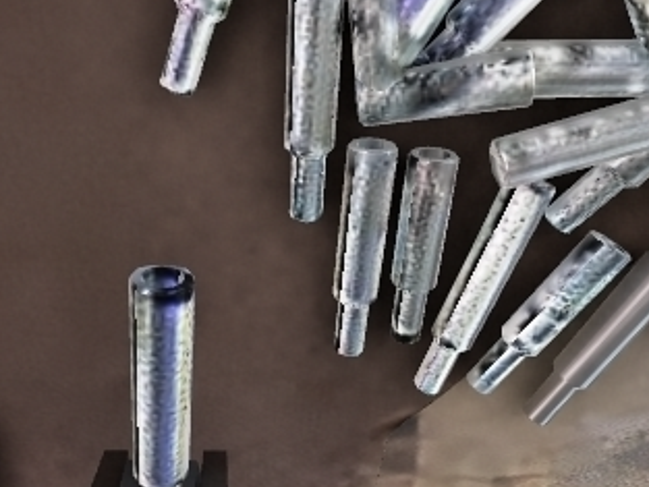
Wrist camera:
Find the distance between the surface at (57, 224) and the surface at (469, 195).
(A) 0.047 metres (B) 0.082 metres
B
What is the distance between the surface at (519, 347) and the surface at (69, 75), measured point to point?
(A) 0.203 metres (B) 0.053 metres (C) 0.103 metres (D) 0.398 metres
C
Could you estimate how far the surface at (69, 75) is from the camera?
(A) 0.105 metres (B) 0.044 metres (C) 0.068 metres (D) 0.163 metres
A
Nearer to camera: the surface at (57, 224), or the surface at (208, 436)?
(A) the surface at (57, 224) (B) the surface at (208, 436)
A
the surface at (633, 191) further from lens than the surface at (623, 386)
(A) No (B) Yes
A
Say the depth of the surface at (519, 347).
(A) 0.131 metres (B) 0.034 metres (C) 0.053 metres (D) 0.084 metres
A
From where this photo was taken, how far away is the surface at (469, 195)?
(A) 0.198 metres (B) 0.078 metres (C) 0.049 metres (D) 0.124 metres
D
